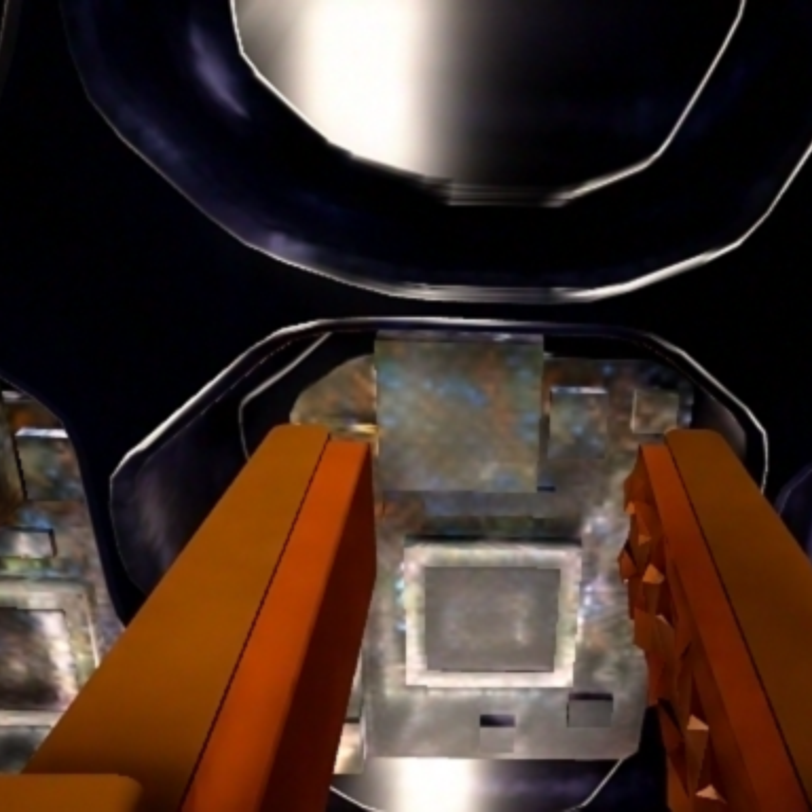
left or right of the gripper, the spot at 648,24? Answer: right
how to center the jaws on the spot at 409,561? left or right, up or down, how much Answer: left 0.4 in, down 0.6 in
Distance the end effector must still advance to draw level with the spot at 648,24? Answer: 0.7 in
